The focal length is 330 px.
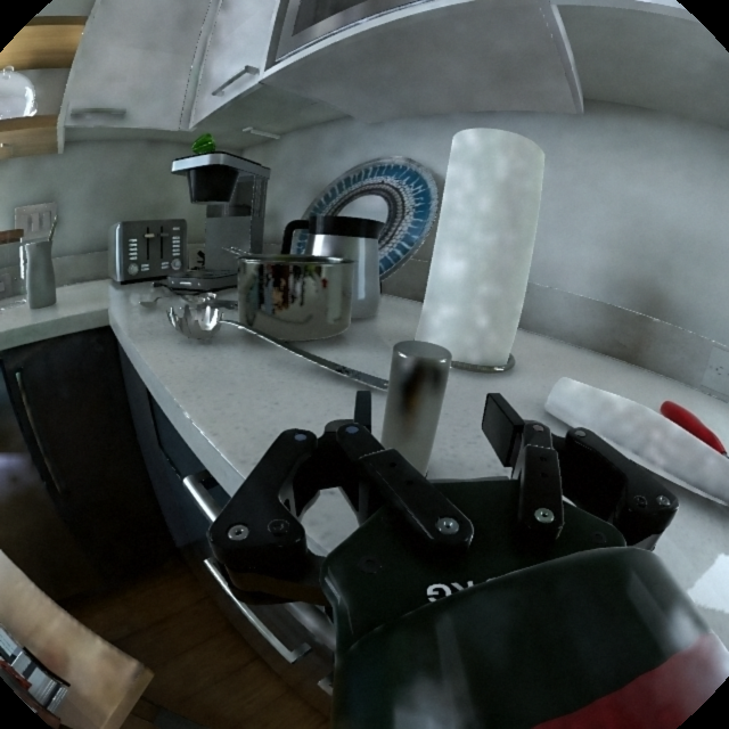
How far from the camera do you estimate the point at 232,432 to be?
220 mm

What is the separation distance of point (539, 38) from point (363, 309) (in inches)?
21.38

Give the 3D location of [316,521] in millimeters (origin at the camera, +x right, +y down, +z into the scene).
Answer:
(-25, 80, 155)

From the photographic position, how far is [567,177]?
0.510 meters

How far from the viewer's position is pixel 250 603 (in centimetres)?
7.0

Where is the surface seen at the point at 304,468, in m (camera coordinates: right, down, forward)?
(-0.021, 0.036, 0.111)

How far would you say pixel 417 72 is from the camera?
1.474 ft

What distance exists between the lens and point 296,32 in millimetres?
411

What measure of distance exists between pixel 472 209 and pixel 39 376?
83.0cm

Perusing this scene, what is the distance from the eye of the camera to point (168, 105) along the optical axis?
659 mm

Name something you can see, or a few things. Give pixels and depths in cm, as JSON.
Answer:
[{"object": "steel pot", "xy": [300, 310], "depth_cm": 38.3}, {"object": "steel pasta server", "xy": [203, 328], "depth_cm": 41.6}, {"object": "metallic cylinder", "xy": [407, 404], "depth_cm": 16.5}, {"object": "white paper towel roll", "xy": [492, 297], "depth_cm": 34.7}]

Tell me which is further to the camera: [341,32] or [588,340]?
[588,340]

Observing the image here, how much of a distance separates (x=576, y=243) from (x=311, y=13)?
0.711 m

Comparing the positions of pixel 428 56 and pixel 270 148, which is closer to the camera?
pixel 428 56

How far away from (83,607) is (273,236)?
1.518 meters

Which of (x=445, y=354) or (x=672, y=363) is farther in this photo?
(x=672, y=363)

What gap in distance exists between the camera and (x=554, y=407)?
280 mm

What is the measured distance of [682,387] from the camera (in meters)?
0.410
